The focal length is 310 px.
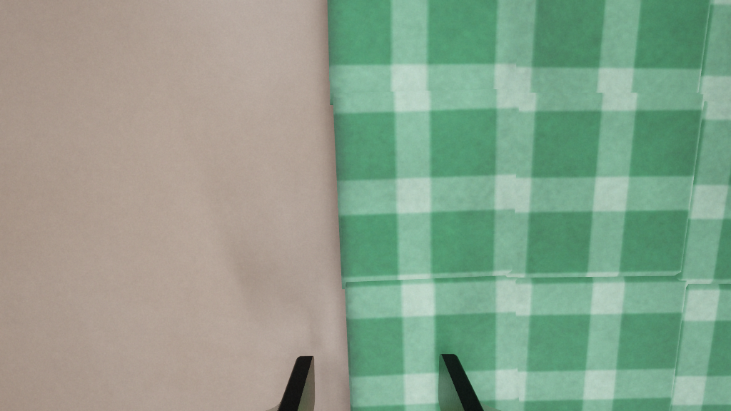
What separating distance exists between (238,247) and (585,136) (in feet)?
0.488

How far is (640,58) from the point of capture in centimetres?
11.8

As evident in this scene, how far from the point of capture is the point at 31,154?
0.406ft

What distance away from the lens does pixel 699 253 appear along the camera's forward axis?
0.423 ft

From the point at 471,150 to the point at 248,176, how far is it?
91 mm

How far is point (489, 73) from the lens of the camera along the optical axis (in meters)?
0.118

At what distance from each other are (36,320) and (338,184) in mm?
144

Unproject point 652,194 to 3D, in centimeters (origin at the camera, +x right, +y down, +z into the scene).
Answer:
(11.8, -0.5, 12.5)

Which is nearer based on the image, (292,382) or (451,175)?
(292,382)

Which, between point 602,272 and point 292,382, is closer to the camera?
point 292,382

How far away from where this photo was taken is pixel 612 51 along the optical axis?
118 millimetres

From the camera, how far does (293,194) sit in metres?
0.128

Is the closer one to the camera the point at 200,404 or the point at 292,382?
the point at 292,382

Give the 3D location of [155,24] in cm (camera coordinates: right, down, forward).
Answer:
(-8.1, -7.0, 11.8)

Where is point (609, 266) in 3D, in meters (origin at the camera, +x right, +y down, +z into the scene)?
(0.103, 0.026, 0.129)

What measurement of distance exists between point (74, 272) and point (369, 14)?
0.161 metres

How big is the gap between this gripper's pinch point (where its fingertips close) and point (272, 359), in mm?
49

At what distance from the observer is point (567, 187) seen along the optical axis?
124 mm

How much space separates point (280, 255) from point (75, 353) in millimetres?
101

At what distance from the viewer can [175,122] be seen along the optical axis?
4.85 inches

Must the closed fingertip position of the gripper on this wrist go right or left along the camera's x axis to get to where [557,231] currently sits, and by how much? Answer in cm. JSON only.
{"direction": "right", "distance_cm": 7.5}

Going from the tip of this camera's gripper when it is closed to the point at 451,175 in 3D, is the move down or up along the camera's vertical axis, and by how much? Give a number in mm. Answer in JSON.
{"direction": "up", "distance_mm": 78}

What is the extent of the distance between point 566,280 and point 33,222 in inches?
8.83

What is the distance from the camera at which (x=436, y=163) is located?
0.400ft

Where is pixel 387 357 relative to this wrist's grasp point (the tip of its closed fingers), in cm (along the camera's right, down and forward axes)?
(0.5, 0.0, 1.1)
